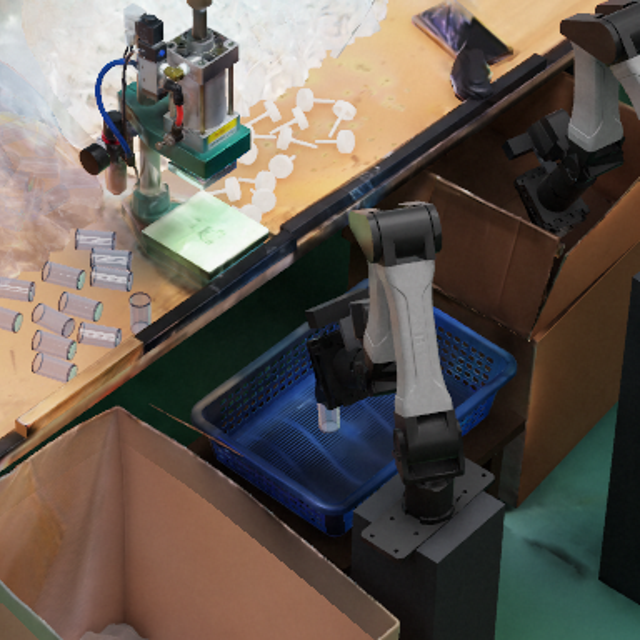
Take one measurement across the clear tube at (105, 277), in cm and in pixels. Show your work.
Real span ≈ 6.1 cm
Edges: (90, 275), (133, 282)
Span in the image = sqrt((133 - 90)^2 + (282 - 275)^2) = 44 px
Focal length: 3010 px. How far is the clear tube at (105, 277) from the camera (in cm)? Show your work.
Distance = focal length * real span / span in the image = 3010 * 6.1 / 44 = 417.3 cm
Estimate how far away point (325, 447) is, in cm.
425.3
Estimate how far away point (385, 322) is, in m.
3.90
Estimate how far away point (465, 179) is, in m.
4.75
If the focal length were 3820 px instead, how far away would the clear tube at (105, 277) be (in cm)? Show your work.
Distance = focal length * real span / span in the image = 3820 * 6.1 / 44 = 529.6 cm
